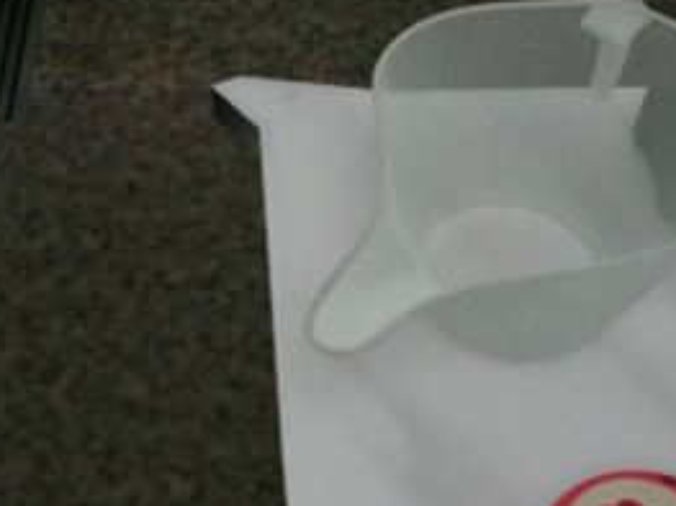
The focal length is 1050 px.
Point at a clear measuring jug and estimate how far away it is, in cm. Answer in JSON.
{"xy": [489, 183], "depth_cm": 58.6}
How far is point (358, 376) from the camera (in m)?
0.522
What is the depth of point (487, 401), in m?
0.518
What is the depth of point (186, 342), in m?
1.460
